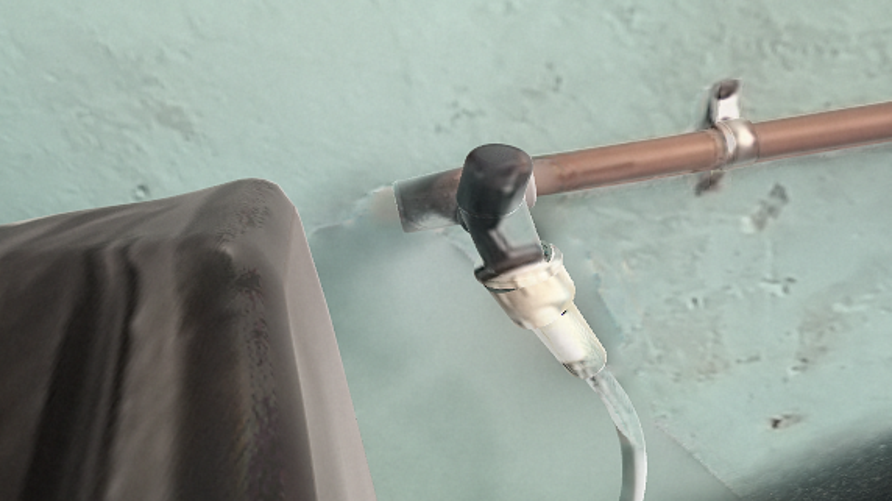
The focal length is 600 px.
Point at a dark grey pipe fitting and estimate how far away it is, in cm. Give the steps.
Position in the image: (506, 250)
Endpoints: (480, 145), (525, 286)
Size in pixels = sqrt((525 - 480)^2 + (286 - 145)^2) = 148 px
True size ≈ 6.5 cm
Depth = focal length * true size / size in pixels = 600 * 6.5 / 148 = 26.4 cm
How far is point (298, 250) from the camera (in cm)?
22.0
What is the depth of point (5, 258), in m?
0.156
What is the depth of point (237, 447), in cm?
10.9
